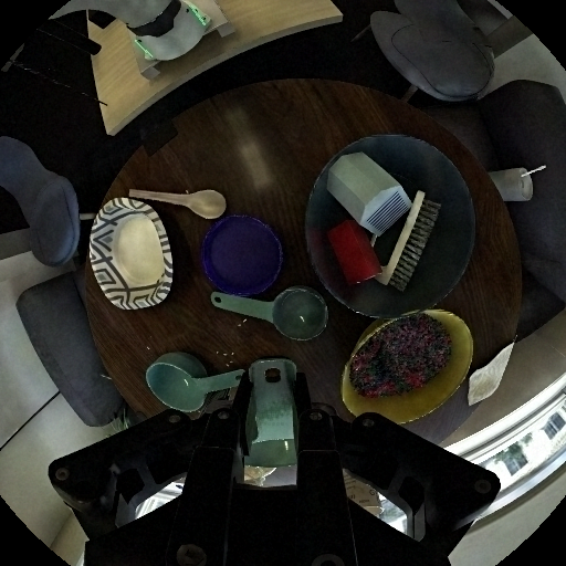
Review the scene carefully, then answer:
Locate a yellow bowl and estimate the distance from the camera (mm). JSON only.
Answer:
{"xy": [462, 341], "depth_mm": 238}

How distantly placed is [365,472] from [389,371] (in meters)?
0.240

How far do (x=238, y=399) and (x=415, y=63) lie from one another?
4.126 ft

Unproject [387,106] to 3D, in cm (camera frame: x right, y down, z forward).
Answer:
(12.1, -20.5, 21.3)

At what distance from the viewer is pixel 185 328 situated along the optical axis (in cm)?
32.6

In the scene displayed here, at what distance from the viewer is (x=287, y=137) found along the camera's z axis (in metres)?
0.238

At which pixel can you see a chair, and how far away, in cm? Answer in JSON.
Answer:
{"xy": [439, 55], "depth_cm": 58.0}

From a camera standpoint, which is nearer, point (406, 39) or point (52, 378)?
point (406, 39)

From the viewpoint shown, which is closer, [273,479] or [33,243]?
[273,479]

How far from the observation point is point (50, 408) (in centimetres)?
87.6

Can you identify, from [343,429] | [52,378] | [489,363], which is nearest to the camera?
[343,429]

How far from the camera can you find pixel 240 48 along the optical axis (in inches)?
15.43

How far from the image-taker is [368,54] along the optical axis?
37.18 inches

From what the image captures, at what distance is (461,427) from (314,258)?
104.2 cm

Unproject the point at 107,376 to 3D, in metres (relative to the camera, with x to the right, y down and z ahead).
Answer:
(-1.087, 0.579, 1.161)

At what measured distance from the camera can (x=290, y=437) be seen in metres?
0.138

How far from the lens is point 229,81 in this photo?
21.42 inches

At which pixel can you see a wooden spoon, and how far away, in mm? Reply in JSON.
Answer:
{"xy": [207, 205], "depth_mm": 268}

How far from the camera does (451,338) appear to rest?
0.258 metres

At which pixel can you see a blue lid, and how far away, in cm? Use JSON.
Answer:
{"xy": [238, 261], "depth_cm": 28.6}

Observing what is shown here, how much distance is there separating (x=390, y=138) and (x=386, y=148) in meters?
0.017
